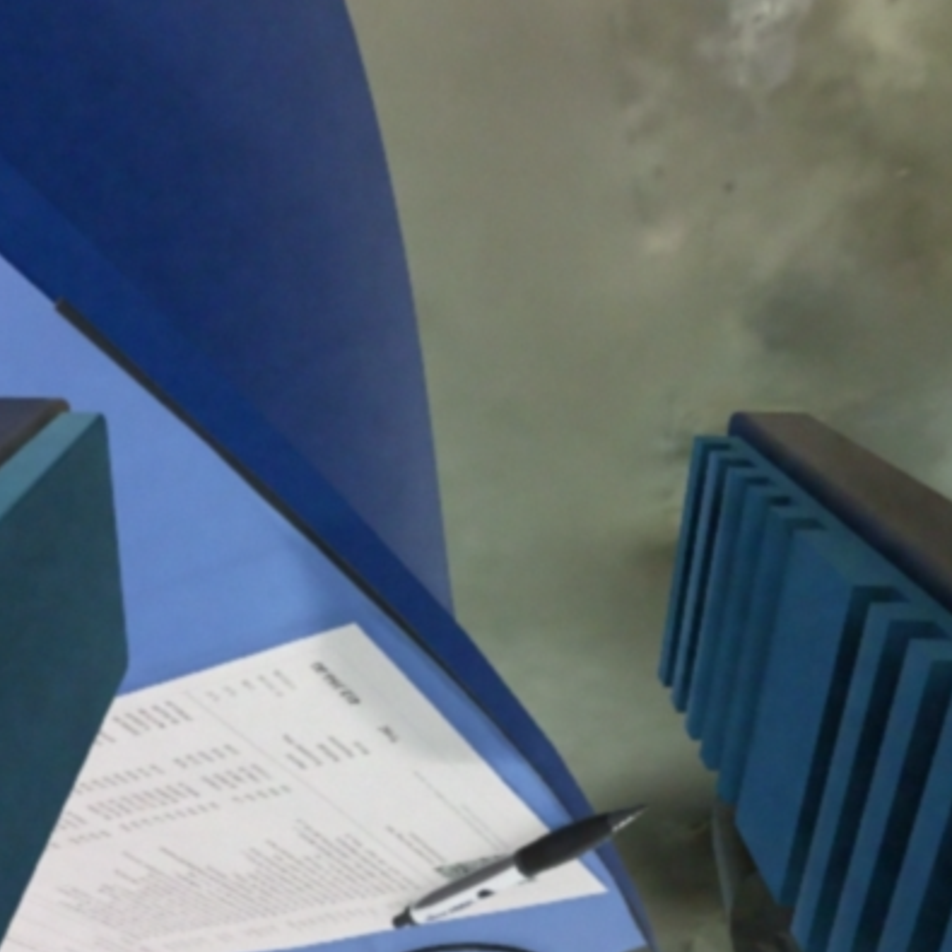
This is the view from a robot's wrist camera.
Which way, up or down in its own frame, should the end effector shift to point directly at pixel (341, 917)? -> down
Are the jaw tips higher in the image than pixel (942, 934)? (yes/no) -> Yes
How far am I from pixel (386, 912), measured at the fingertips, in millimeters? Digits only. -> 361
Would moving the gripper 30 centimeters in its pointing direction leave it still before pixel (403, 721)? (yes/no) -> No
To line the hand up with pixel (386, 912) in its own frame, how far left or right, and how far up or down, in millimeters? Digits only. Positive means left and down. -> (-3, 256)
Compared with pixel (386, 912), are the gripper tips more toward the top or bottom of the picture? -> Top
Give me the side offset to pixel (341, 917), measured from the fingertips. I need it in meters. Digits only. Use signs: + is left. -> 0.016
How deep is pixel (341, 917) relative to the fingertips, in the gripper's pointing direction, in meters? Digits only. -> 0.258
